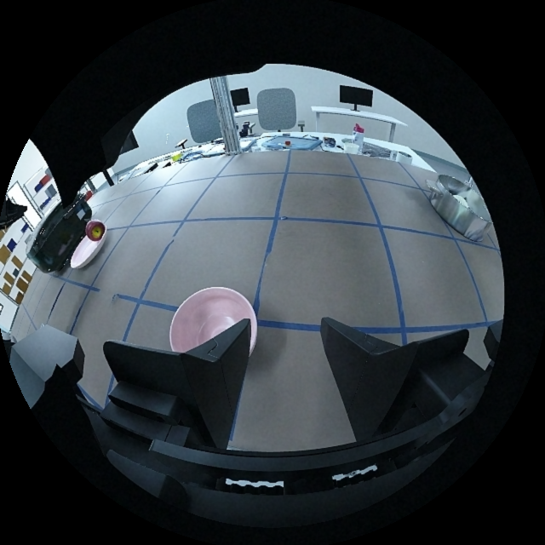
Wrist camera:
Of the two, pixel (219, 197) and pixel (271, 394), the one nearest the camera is pixel (271, 394).
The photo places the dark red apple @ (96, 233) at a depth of 448 mm.
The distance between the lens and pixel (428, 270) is 298 mm.
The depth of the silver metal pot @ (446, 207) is 355 mm.
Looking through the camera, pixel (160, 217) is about 489 mm away.
